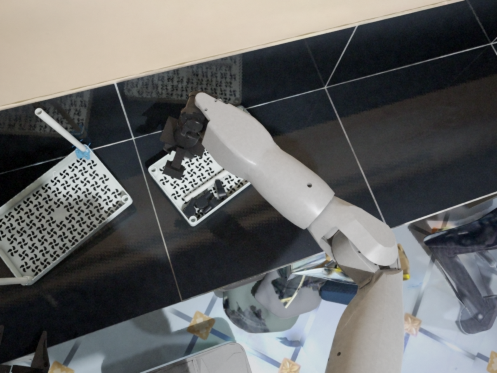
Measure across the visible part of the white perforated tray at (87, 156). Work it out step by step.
Physical size ≈ 33.7 cm
Edges: (1, 257), (109, 172)
Size in pixels = √((109 - 1)² + (257 - 172)²) = 137 px
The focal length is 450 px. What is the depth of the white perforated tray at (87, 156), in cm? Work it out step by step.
Distance = focal length · physical size / size in pixels = 450 · 33.7 / 137 = 110.7 cm
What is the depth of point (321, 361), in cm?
192.5
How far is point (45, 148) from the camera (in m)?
1.150
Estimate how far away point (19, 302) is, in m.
1.100
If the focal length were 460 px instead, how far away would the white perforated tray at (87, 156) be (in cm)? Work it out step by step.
Distance = focal length · physical size / size in pixels = 460 · 33.7 / 137 = 113.2 cm
